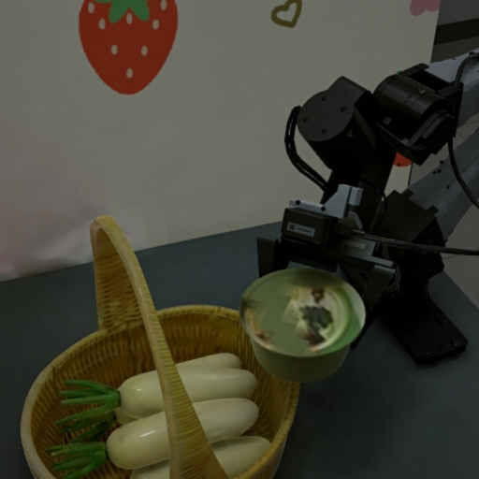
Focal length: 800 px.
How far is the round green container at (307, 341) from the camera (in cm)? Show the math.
Physical span: about 11.0 cm
Edges: (245, 291), (347, 350)
Span in pixels = sqrt((347 - 245)^2 + (350 - 291)^2) = 118 px
Distance = focal length * physical span / span in pixels = 800 * 11.0 / 118 = 74.6 cm
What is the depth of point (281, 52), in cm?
101.8
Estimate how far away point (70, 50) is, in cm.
91.7
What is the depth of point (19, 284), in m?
1.044
